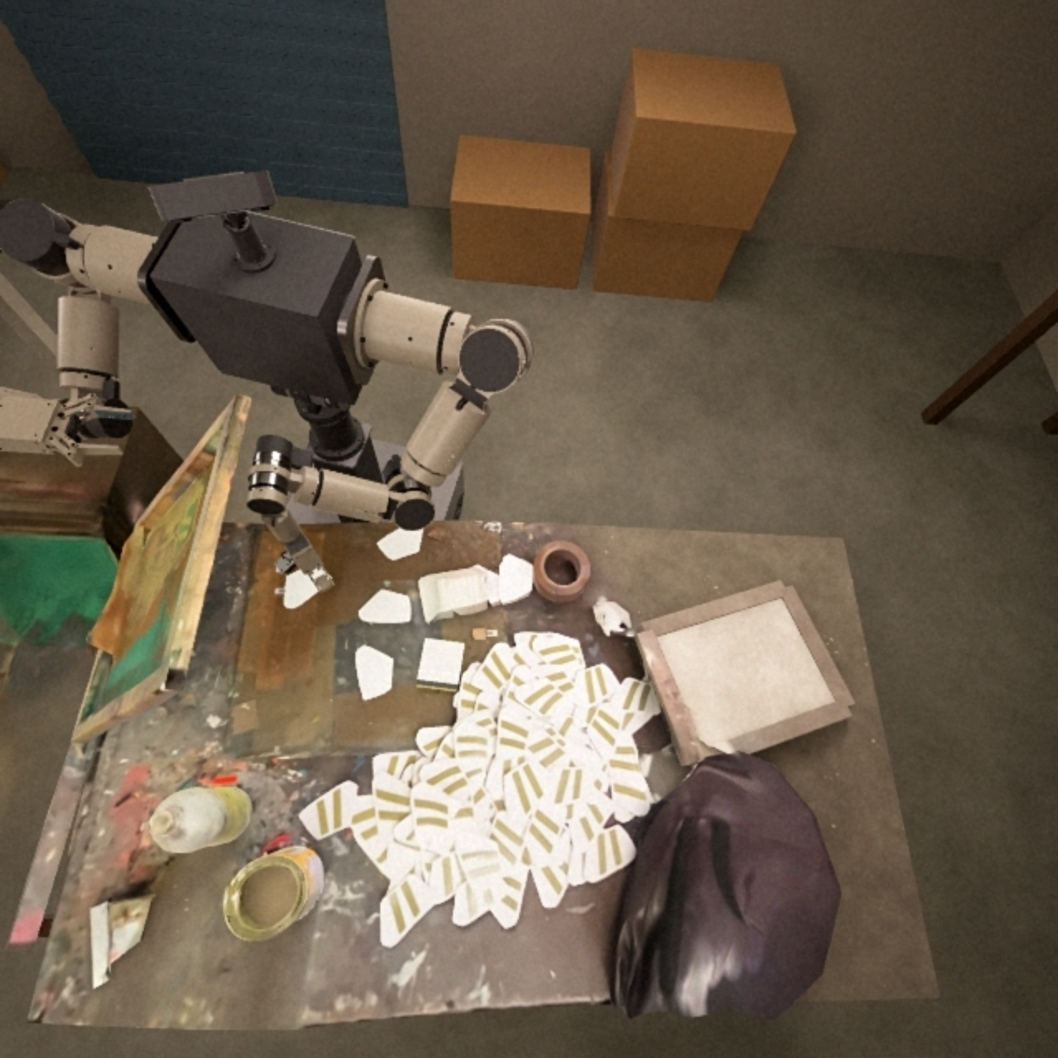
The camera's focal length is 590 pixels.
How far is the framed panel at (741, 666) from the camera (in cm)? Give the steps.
Real size ≈ 28.9 cm
Edges: (717, 600), (771, 747)
Size in the image = √((771 − 717)² + (747 − 600)²) = 157 px
Depth = focal length × real size / size in the image = 590 × 28.9 / 157 = 108.6 cm
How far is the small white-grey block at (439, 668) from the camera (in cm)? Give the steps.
Real size ≈ 9.5 cm
Edges: (436, 689), (444, 640)
Size in the image = √((444 − 436)² + (689 − 640)²) = 50 px
Depth = focal length × real size / size in the image = 590 × 9.5 / 50 = 112.1 cm
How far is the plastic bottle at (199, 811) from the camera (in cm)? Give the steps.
Real size ≈ 9.0 cm
Edges: (193, 788), (208, 846)
Size in the image = √((208 − 193)² + (846 − 788)²) = 60 px
Depth = focal length × real size / size in the image = 590 × 9.0 / 60 = 88.5 cm
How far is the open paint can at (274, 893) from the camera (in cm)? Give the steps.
Real size ≈ 10.7 cm
Edges: (251, 862), (295, 921)
Size in the image = √((295 − 251)² + (921 − 862)²) = 74 px
Depth = focal length × real size / size in the image = 590 × 10.7 / 74 = 85.3 cm
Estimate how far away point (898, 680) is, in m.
2.077
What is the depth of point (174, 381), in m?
2.391
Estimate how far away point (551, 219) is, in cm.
245.5
